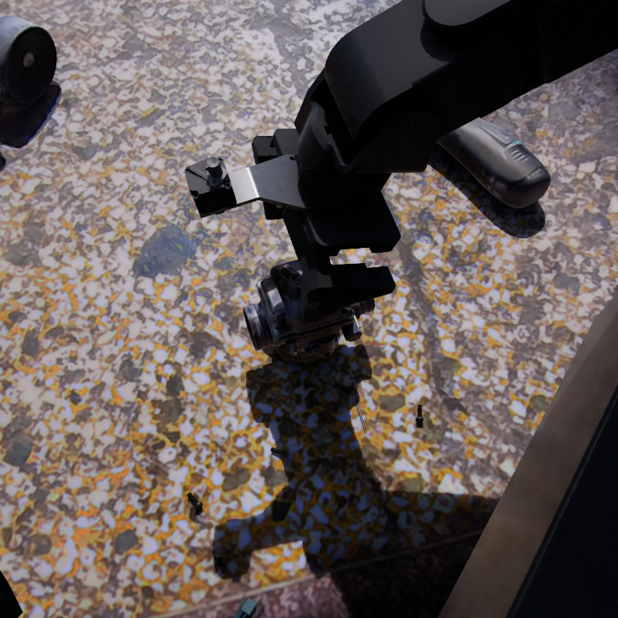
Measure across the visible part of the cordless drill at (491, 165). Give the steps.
Actual span: about 5.4 cm
Opposite edges: (478, 180), (516, 140)
Span in the image = sqrt((516 - 478)^2 + (180 - 140)^2) = 55 px
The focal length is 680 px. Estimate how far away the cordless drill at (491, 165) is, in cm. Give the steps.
Distance from the camera = focal length * actual span / span in the image = 680 * 5.4 / 55 = 66.8 cm
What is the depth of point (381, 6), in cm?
85.4
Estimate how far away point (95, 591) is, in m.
0.531
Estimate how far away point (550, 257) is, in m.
0.683
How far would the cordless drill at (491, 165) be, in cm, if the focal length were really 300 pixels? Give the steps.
Distance from the camera = focal length * actual span / span in the image = 300 * 5.4 / 55 = 29.5 cm
